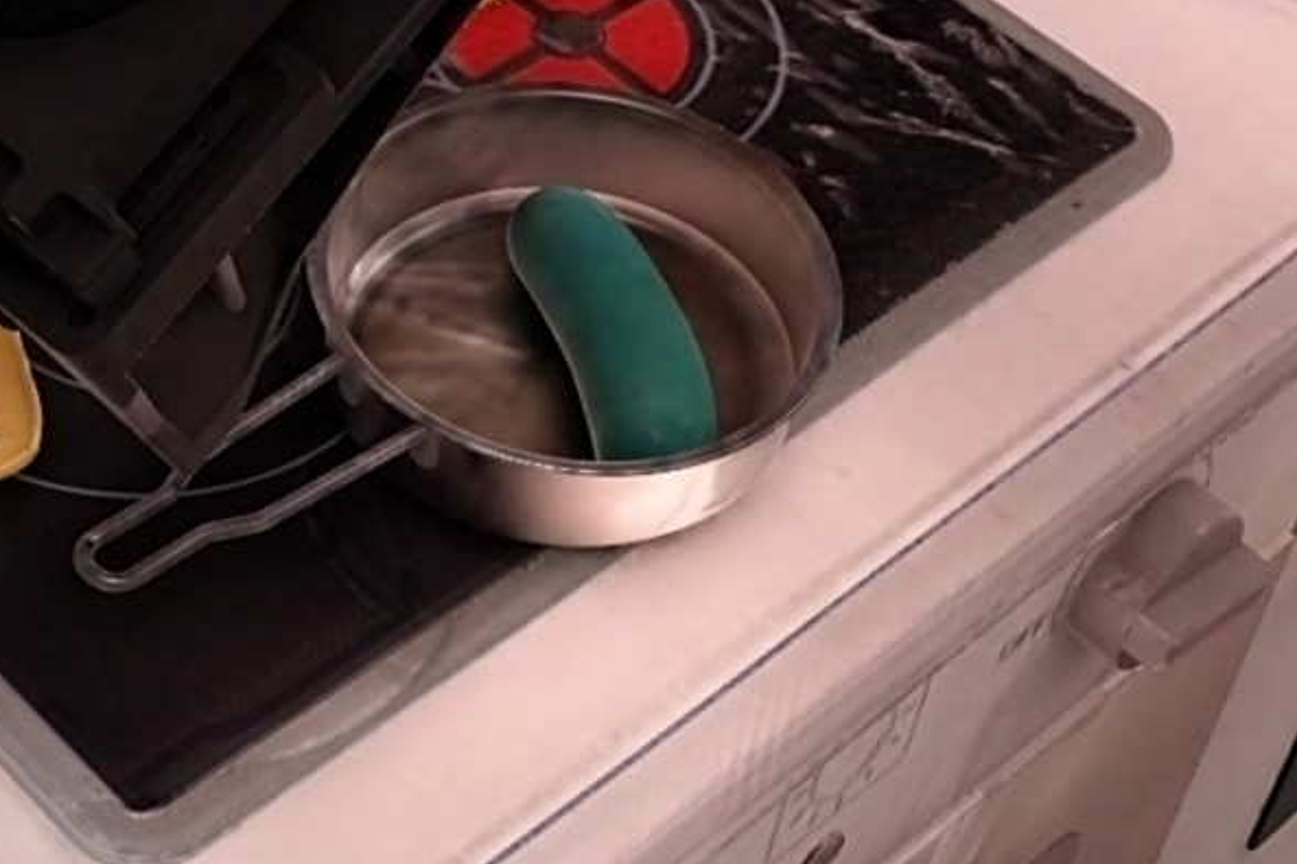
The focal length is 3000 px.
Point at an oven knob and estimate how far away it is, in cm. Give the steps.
Pixel: (1151, 609)
Endpoints: (1099, 653), (1238, 514)
Apparent span = √((1238 − 1099)² + (653 − 514)²) = 197 px
True span ≈ 4.1 cm
Distance = focal length × true span ÷ apparent span = 3000 × 4.1 ÷ 197 = 62.4 cm
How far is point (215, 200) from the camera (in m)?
0.387
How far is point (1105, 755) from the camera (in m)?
0.700
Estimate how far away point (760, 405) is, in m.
0.558
